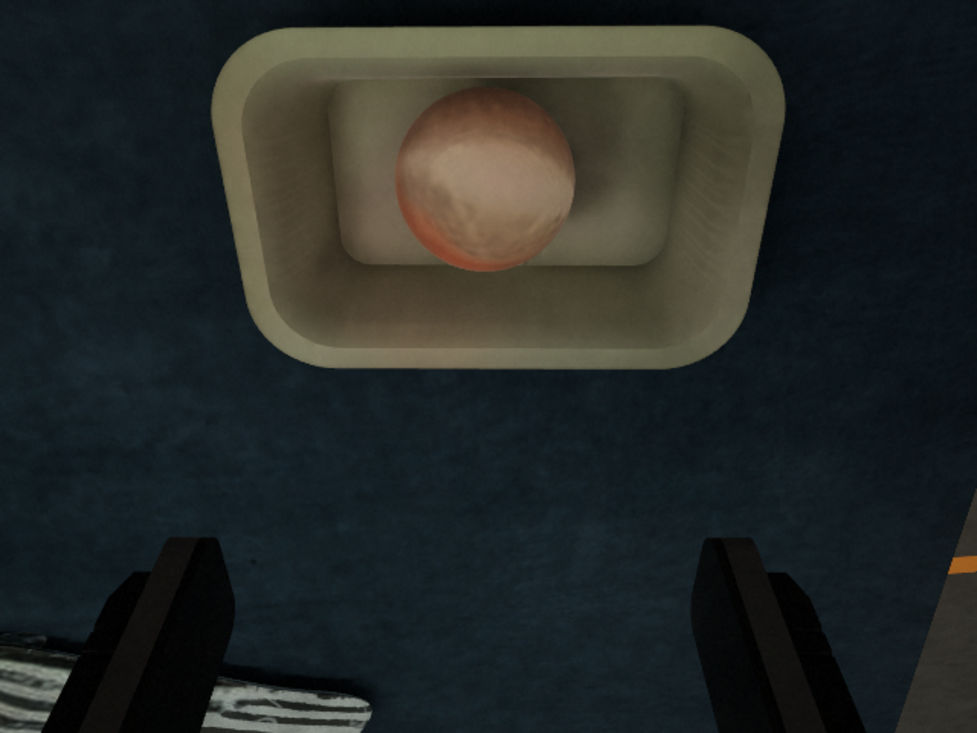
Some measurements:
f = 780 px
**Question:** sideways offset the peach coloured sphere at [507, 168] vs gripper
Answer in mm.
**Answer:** 11 millimetres right

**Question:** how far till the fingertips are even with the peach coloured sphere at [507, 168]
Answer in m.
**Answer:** 0.148 metres

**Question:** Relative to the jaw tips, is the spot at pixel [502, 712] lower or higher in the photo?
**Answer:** lower

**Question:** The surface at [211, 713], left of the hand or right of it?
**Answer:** left

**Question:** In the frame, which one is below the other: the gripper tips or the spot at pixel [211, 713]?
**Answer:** the spot at pixel [211, 713]

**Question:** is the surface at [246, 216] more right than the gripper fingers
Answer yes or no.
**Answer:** no

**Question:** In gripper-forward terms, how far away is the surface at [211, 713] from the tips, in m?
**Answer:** 0.191 metres

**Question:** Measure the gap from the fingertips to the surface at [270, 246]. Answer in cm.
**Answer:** 18.4 centimetres

